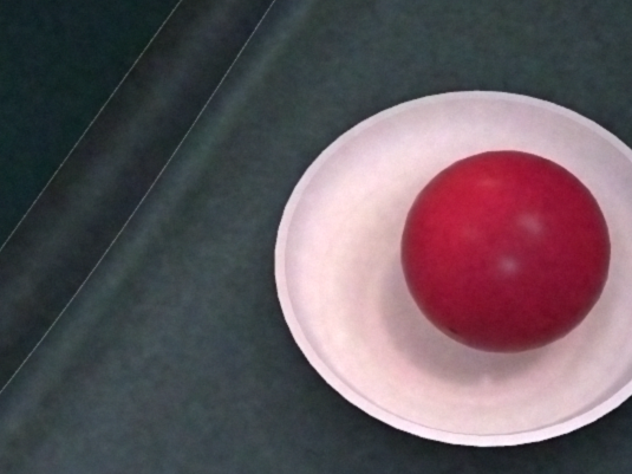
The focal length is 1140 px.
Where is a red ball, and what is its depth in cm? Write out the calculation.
Position in the image: (508, 264)
Edge pixels: (400, 251), (610, 251)
Size in pixels = 610 − 400 = 210 px
True size ≈ 5.0 cm
Distance = focal length × true size / size in pixels = 1140 × 5.0 / 210 = 27.1 cm
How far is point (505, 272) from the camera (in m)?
0.262
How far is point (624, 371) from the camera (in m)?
0.273
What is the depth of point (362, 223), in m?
0.314
